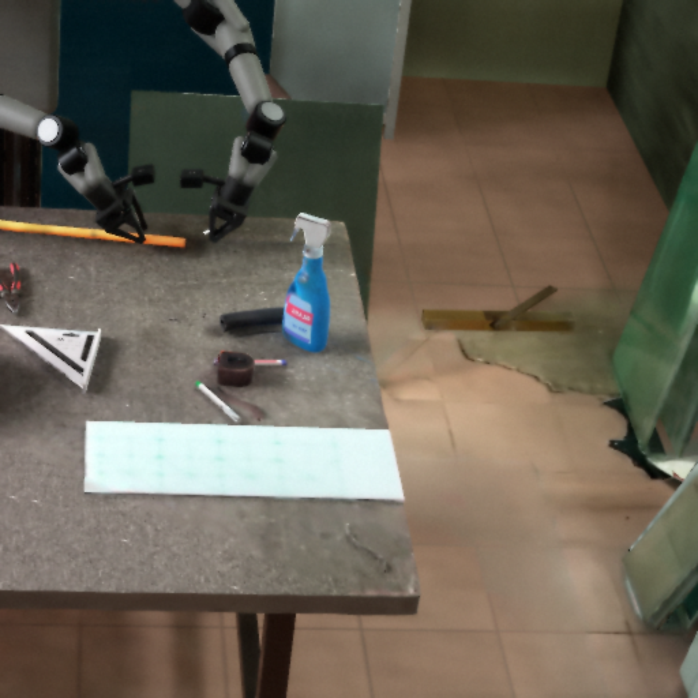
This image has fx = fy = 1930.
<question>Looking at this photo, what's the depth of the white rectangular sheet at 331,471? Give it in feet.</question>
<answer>It's 10.4 ft away.</answer>
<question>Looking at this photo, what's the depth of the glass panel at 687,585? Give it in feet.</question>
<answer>It's 13.3 ft away.</answer>
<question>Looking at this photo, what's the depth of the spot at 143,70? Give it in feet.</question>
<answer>It's 15.1 ft away.</answer>
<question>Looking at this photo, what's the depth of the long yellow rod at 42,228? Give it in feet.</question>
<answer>It's 12.3 ft away.</answer>
